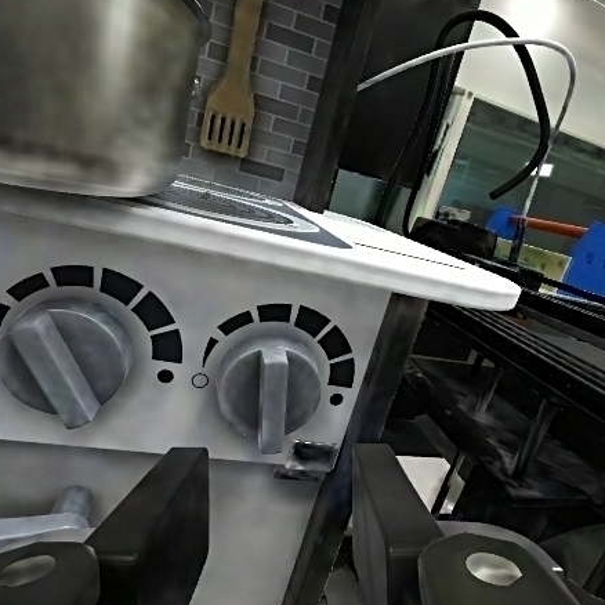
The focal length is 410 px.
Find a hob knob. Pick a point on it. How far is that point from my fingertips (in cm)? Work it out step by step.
Where the fingertips would meet: at (278, 495), depth ≈ 8.0 cm
Hob knob: at (283, 395), depth ≈ 14.2 cm
Ahead = object depth - fingertip depth = 14.2 - 8.0 = 6.2 cm
Right of the fingertips ≈ -0.1 cm
Down from the fingertips ≈ -0.7 cm
Total distance = √(ahead² + right² + down²) = √(6.2² + (-0.1)² + (-0.7)²) = 6.2 cm
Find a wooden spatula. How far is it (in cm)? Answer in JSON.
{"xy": [221, 102], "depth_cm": 35.5}
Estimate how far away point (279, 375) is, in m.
0.139
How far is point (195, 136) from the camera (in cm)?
37.2
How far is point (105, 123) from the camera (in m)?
0.098
